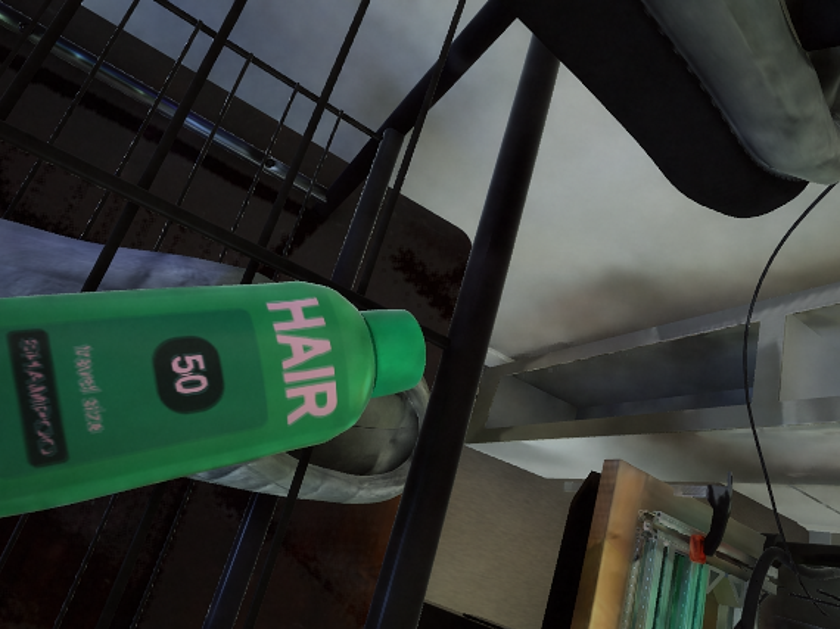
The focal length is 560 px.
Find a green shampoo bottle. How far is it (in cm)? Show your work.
Position in the image: (177, 389)
Opposite edges: (169, 287), (181, 477)
Size in pixels = √((181 - 169)² + (477 - 287)²) = 190 px
Real size ≈ 3.9 cm
Depth = focal length × real size / size in pixels = 560 × 3.9 / 190 = 11.5 cm
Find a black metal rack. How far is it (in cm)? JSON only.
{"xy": [484, 25], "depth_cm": 28.9}
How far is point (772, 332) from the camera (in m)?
0.877
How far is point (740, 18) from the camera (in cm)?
10.5
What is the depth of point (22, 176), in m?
0.385
